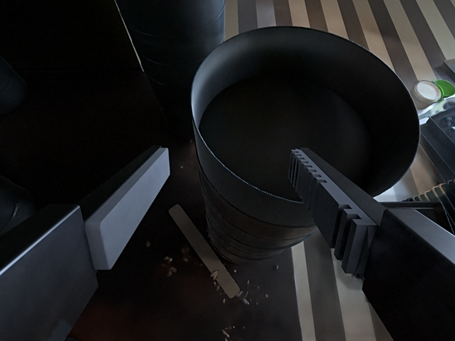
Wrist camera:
Is point (200, 272) positioned less than 76 cm from the arm's fingertips? Format: JSON
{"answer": true}
Find which of the flat beige stick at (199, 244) and point (287, 45) is closer to the robot's fingertips. Format: JSON
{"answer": "point (287, 45)"}
Point (292, 34) sideways from the fingers: how far in cm? Format: JSON Count right as positive.
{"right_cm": 5.2}
For alignment with point (292, 34), how much vertical motion in the tool frame does the gripper need in cm? Format: JSON Positive means up.
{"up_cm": 6.6}
Along the approach axis only, how far from the fingertips to point (292, 34) in cm? Format: JSON
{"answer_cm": 13.4}
